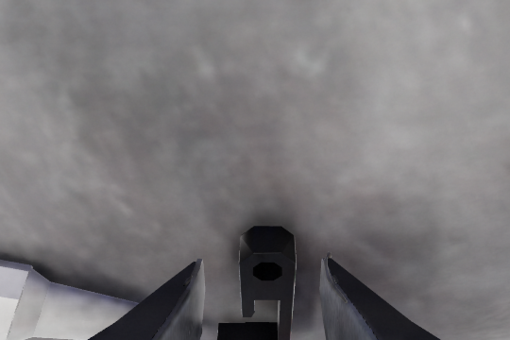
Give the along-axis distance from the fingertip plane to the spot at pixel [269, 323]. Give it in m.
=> Roughly 0.021m.
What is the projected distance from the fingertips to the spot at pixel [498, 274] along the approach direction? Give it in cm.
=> Approx. 1.1cm.
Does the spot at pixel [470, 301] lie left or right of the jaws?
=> That's right.
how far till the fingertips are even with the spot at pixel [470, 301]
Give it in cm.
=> 1.6cm.
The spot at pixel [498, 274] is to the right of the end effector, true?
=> Yep
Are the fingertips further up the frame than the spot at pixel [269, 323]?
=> Yep.
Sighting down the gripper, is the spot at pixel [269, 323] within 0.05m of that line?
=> Yep
